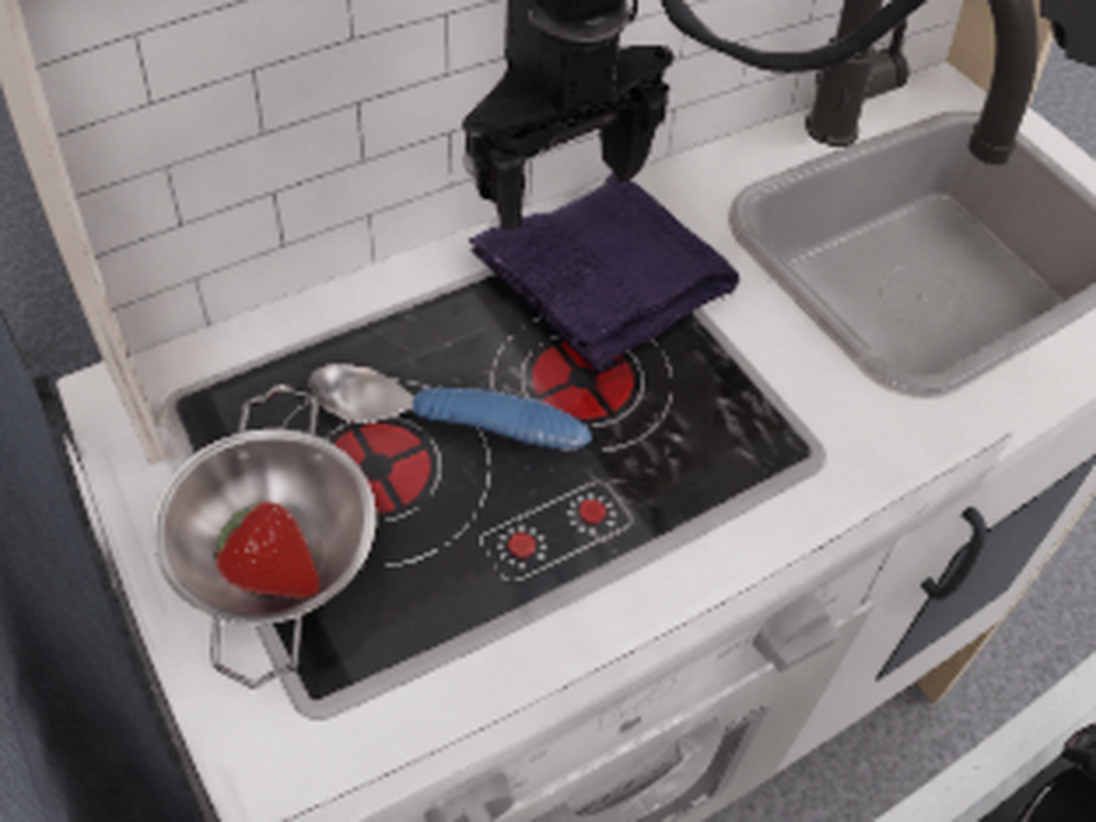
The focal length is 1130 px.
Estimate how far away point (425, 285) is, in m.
0.607
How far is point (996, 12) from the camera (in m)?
0.548
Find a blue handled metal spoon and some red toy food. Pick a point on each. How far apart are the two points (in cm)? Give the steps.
Blue handled metal spoon: pixel (386, 400), depth: about 54.2 cm
Red toy food: pixel (253, 547), depth: about 44.0 cm
Offset across the image: about 6.5 cm
Depth offset = 54.2 - 44.0 = 10.2 cm
Straight-line distance = sqrt(offset across the image^2 + depth offset^2) = sqrt(6.5^2 + 10.2^2) = 12.1 cm
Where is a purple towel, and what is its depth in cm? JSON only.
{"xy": [611, 299], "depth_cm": 58.3}
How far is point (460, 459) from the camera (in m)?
0.526
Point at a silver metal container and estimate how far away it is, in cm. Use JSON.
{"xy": [337, 501], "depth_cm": 49.3}
